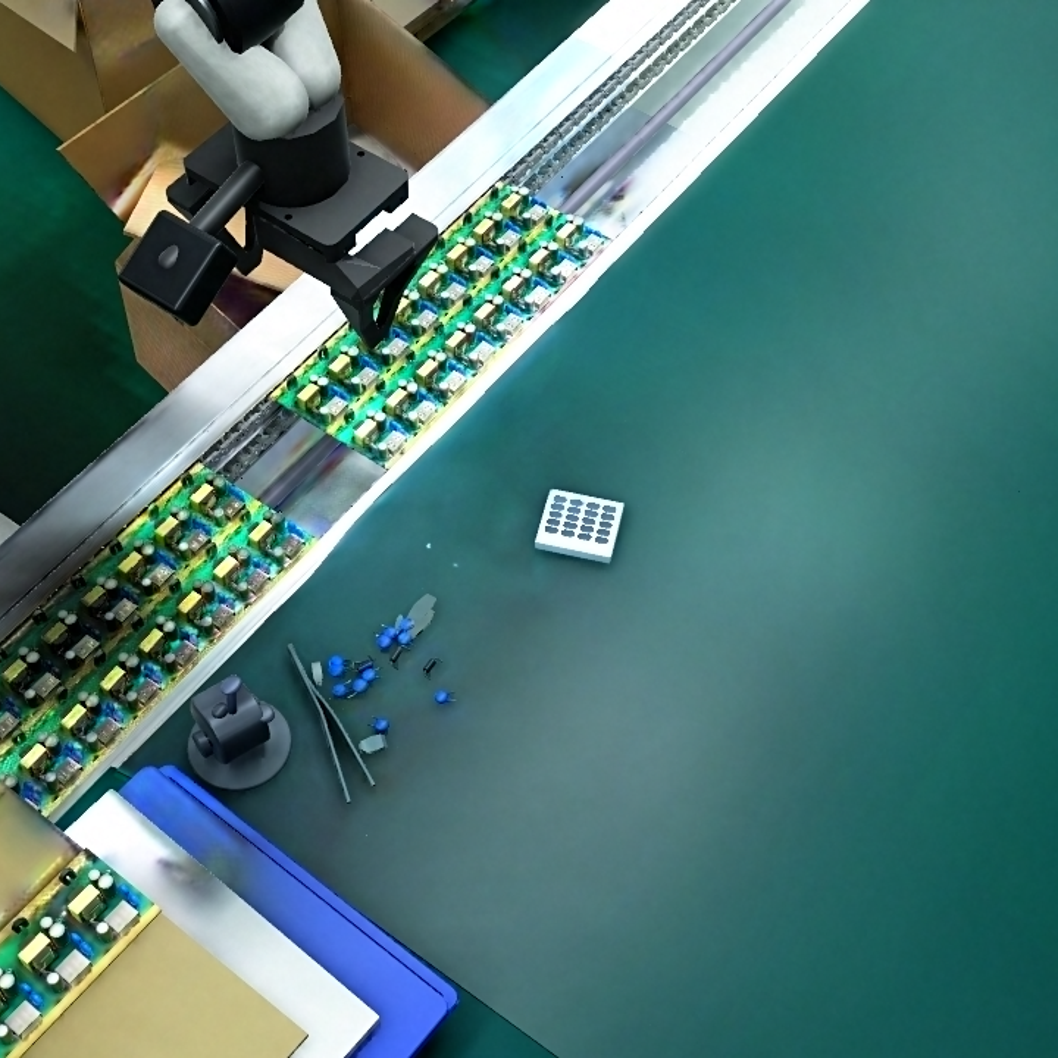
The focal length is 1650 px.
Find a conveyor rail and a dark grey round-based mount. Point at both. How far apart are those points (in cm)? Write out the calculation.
Conveyor rail: pixel (274, 346), depth ≈ 106.3 cm
Dark grey round-based mount: pixel (241, 753), depth ≈ 85.3 cm
Difference in the image plane ≈ 23.3 cm
Depth difference = 106.3 - 85.3 = 21.0 cm
Distance = √(difference in the image plane² + depth difference²) = √(23.3² + 21.0²) = 31.4 cm
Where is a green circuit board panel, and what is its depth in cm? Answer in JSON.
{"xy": [382, 416], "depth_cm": 101.8}
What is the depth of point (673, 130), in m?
1.330
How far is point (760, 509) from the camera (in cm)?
97.9
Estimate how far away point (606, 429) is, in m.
1.013
